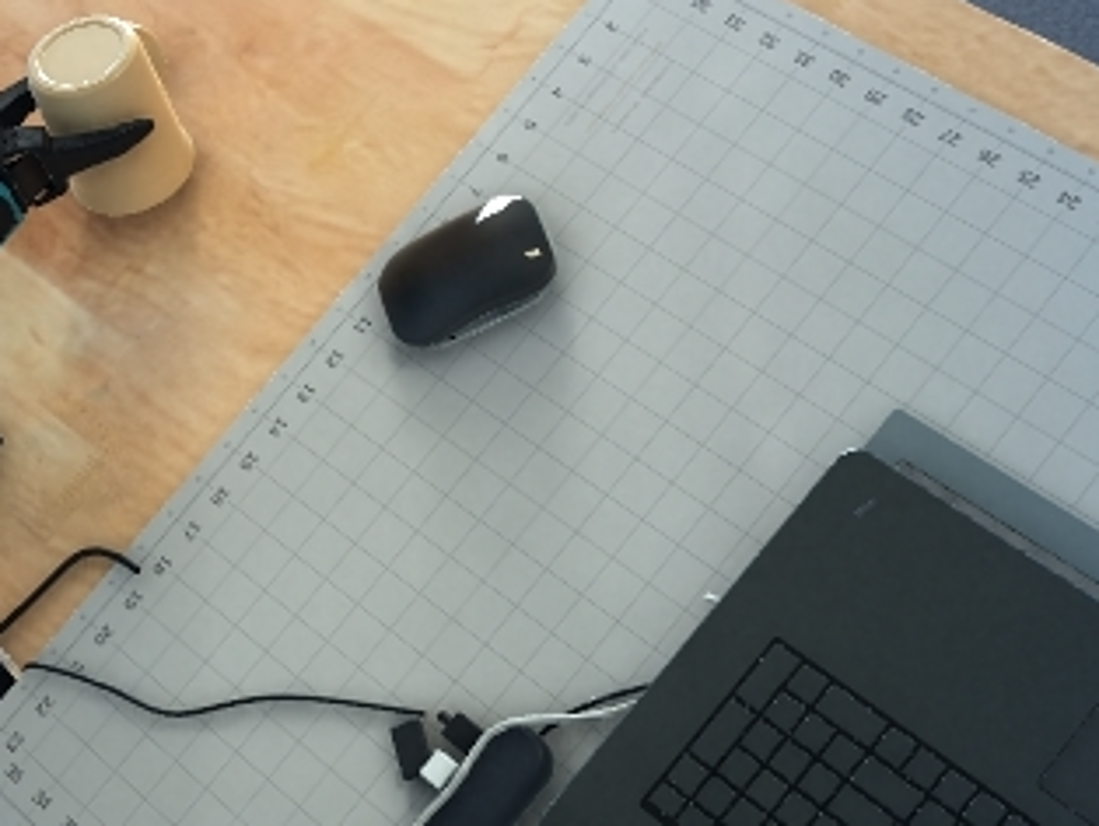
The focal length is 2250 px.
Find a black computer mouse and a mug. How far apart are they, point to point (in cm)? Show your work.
Black computer mouse: pixel (502, 264), depth ≈ 123.4 cm
Mug: pixel (75, 92), depth ≈ 129.2 cm
Difference in the image plane ≈ 26.5 cm
Depth difference = 129.2 - 123.4 = 5.8 cm
Distance = √(difference in the image plane² + depth difference²) = √(26.5² + 5.8²) = 27.1 cm
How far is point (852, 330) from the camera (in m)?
1.183
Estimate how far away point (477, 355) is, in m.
1.255
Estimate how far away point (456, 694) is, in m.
1.174
